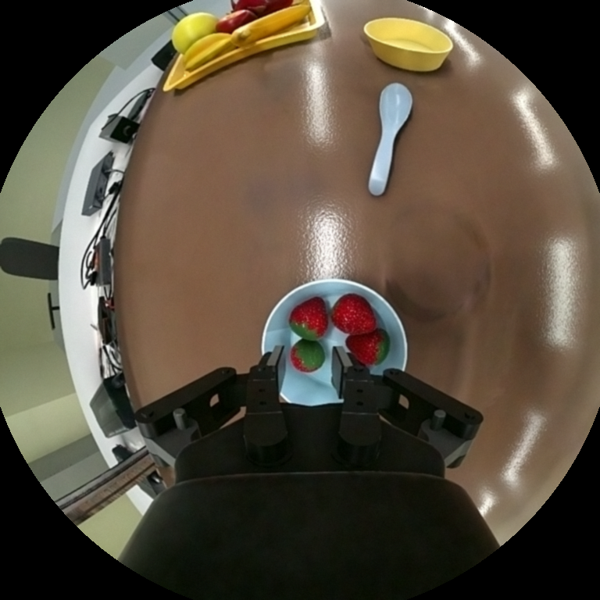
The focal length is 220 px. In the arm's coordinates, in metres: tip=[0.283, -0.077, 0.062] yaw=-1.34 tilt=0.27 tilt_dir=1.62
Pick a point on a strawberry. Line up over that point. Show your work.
Strawberry: pixel (305, 351)
Where the gripper would land: (325, 339)
Offset right in the image ~ -0.011 m
Offset up in the image ~ -0.005 m
Image right, in the arm's axes = (cos(yaw), sin(yaw)) = (cos(-1.34), sin(-1.34)) = (0.229, -0.973)
Image up, in the arm's axes = (-sin(yaw), cos(yaw)) = (0.973, 0.229)
Move = offset right * image right + offset up * image up = -0.011 * (0.229, -0.973) + (-0.005) * (0.973, 0.229) = (-0.007, 0.010) m
Goal = tip + move = (0.283, -0.077) + (-0.007, 0.010) = (0.276, -0.067) m
Distance to move = sqrt((-0.007)**2 + 0.010**2) = 0.012 m
Lined up before moving (within 0.02 m)? 0.012 < 0.02, so yes
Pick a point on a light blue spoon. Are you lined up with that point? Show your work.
Light blue spoon: pixel (393, 111)
Where the gripper would land: (325, 339)
Offset right in the image ~ 0.080 m
Offset up in the image ~ 0.250 m
Image right, in the arm's axes = (cos(yaw), sin(yaw)) = (cos(-1.34), sin(-1.34)) = (0.229, -0.973)
Image up, in the arm's axes = (-sin(yaw), cos(yaw)) = (0.973, 0.229)
Move = offset right * image right + offset up * image up = 0.080 * (0.229, -0.973) + 0.250 * (0.973, 0.229) = (0.262, -0.021) m
Goal = tip + move = (0.283, -0.077) + (0.262, -0.021) = (0.545, -0.098) m
Distance to move = sqrt(0.262**2 + (-0.021)**2) = 0.263 m
Lined up (within 0.02 m)? 0.263 >= 0.02, so no
